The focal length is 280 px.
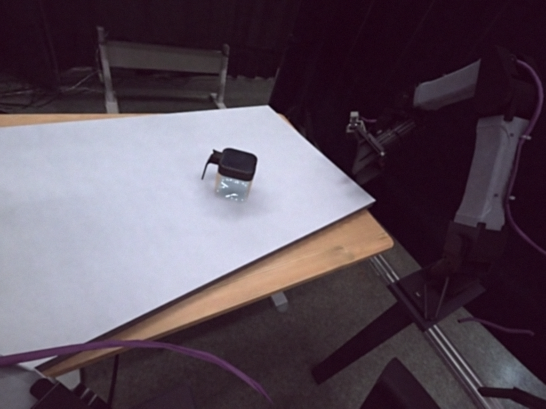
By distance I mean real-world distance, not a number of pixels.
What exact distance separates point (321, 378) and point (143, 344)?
0.929 metres

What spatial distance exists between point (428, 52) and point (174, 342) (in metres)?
1.820

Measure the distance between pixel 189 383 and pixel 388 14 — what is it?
199.5 cm

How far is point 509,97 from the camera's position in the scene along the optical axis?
454 mm

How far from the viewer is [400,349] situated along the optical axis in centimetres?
119.7

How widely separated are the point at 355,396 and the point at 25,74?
2.468 meters

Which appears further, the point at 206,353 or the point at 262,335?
the point at 262,335

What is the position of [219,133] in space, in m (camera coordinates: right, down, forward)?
(-0.148, -0.199, 0.781)

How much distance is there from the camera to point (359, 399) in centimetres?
101.6

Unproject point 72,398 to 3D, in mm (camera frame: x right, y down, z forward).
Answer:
(-144, 140, 201)

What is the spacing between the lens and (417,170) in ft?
5.124

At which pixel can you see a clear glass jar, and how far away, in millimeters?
(238, 162), 563 millimeters

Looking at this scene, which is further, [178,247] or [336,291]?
[336,291]

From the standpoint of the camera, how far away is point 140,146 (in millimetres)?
653

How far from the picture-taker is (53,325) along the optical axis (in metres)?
0.363

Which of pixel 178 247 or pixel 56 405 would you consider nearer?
pixel 56 405

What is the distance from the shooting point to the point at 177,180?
24.03 inches

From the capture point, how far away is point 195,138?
73.4 cm
